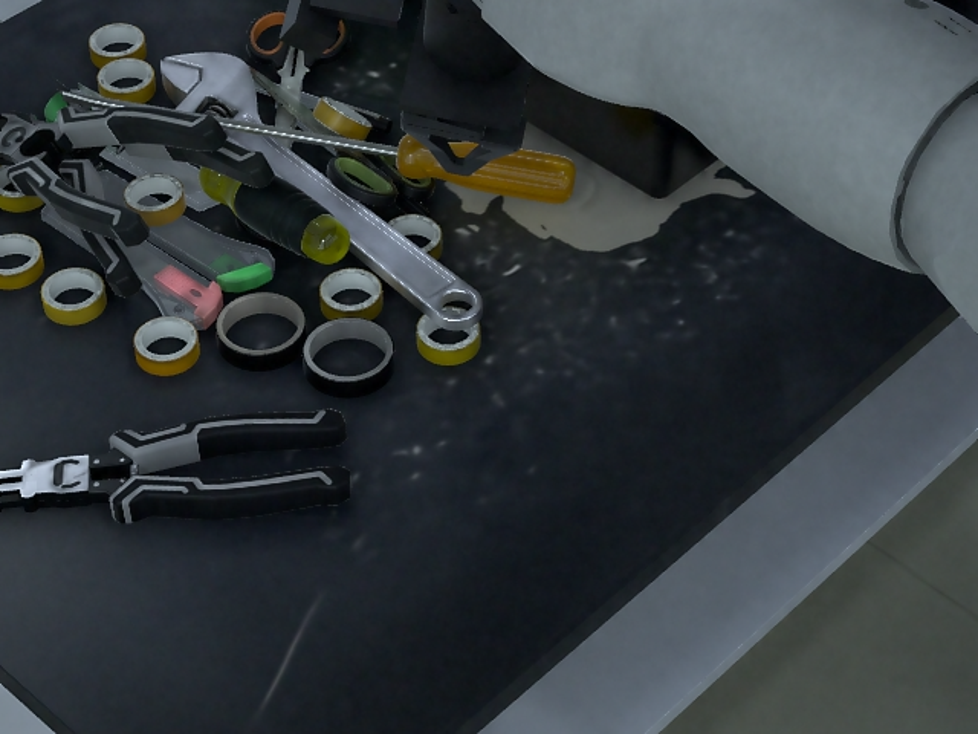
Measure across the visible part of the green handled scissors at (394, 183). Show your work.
Actual span ≈ 6.4 cm
Opposite edges: (327, 172), (433, 190)
Span in pixels = √((433 - 327)² + (190 - 172)²) = 108 px
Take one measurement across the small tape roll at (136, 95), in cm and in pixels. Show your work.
Actual span ≈ 3.5 cm
Opposite edges: (97, 81), (154, 81)
Span in pixels = 154 - 97 = 57 px
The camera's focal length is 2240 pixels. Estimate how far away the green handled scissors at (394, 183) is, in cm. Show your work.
Depth = focal length × actual span / span in pixels = 2240 × 6.4 / 108 = 132.7 cm
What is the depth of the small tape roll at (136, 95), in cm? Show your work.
Depth = focal length × actual span / span in pixels = 2240 × 3.5 / 57 = 137.5 cm
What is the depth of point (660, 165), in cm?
131.1
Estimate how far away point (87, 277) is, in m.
1.27
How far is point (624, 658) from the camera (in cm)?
160.9
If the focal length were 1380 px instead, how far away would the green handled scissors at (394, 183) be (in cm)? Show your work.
Depth = focal length × actual span / span in pixels = 1380 × 6.4 / 108 = 81.8 cm
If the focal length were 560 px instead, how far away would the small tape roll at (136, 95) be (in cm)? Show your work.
Depth = focal length × actual span / span in pixels = 560 × 3.5 / 57 = 34.4 cm
